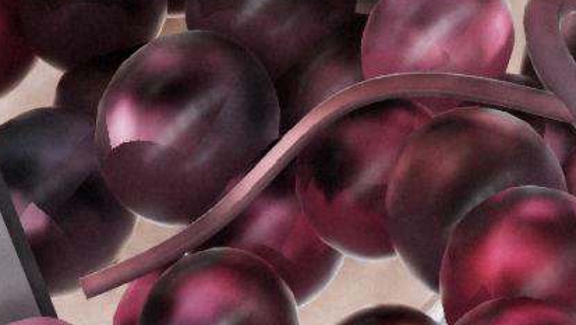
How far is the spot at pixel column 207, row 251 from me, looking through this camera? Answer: 45.4cm
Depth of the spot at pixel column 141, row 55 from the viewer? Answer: 47.6cm
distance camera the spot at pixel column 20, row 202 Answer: 48.2cm
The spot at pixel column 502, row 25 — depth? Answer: 47.5cm
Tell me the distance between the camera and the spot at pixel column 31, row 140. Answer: 48.5cm
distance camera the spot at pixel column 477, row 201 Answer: 44.8cm
